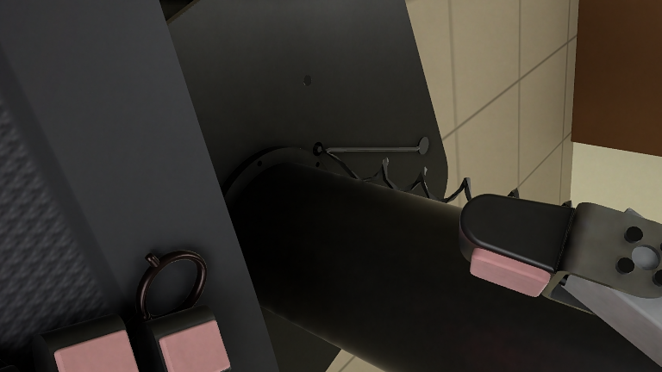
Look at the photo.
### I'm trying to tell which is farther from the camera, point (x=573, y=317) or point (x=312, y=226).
Checking point (x=573, y=317) against point (x=312, y=226), the farther from the camera turns out to be point (x=312, y=226).

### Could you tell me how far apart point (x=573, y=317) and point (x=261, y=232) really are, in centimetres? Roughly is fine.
The distance separating point (x=573, y=317) and point (x=261, y=232) is roughly 30 centimetres.

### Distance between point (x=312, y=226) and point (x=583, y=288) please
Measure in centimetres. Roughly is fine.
Straight-line distance, point (x=312, y=226) to point (x=583, y=288): 39 centimetres.

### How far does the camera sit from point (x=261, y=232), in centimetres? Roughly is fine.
The depth of point (x=261, y=232) is 56 centimetres.

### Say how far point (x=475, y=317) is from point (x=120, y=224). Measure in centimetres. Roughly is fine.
Point (x=475, y=317) and point (x=120, y=224) sit about 29 centimetres from each other.

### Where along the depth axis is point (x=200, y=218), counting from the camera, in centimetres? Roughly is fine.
In this image, the depth of point (x=200, y=218) is roughly 23 centimetres.

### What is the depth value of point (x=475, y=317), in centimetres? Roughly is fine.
The depth at point (x=475, y=317) is 42 centimetres.

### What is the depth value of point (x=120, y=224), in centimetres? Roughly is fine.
In this image, the depth of point (x=120, y=224) is roughly 20 centimetres.

